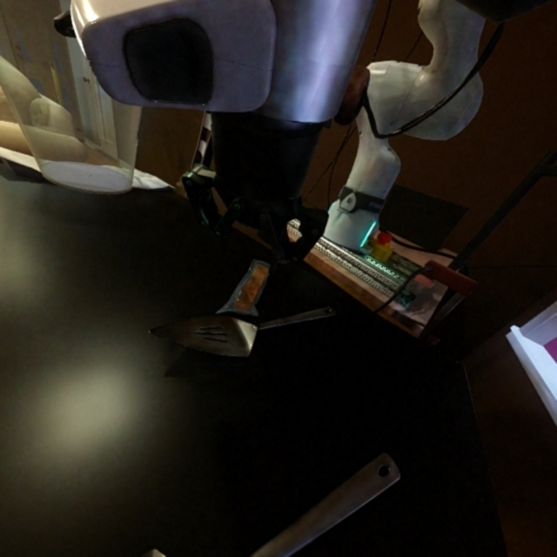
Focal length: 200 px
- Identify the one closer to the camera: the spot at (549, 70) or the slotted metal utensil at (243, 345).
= slotted metal utensil at (243, 345)
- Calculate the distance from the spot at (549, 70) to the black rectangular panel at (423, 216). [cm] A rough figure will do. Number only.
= 75
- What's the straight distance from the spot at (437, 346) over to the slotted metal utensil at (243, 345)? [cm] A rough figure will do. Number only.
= 172
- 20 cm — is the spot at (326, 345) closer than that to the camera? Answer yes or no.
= No
